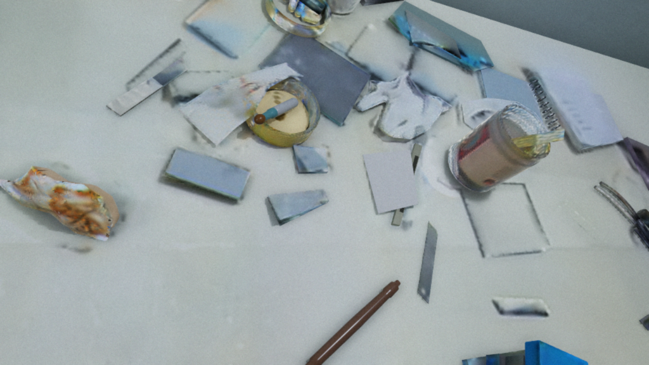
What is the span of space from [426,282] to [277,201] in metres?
0.193

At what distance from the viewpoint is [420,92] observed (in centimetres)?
58.7

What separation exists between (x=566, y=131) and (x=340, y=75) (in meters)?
0.450

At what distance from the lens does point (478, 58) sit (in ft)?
2.298

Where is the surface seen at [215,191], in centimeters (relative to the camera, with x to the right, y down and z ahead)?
(-10.9, 0.9, 40.6)

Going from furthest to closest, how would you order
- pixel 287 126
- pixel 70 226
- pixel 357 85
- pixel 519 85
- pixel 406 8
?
1. pixel 519 85
2. pixel 406 8
3. pixel 357 85
4. pixel 287 126
5. pixel 70 226

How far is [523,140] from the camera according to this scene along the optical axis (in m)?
0.502

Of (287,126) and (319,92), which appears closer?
(287,126)

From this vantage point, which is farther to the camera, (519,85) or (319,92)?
(519,85)

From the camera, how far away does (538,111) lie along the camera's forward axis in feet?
2.341

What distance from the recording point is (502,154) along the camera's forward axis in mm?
488

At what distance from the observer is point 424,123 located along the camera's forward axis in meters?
0.556

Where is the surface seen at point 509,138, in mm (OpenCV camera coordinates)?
(217, -52, 476)

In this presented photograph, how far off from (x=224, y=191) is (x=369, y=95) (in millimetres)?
248

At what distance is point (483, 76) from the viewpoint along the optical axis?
2.265 ft

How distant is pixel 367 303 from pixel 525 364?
0.168 meters

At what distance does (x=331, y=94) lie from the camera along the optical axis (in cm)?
52.3
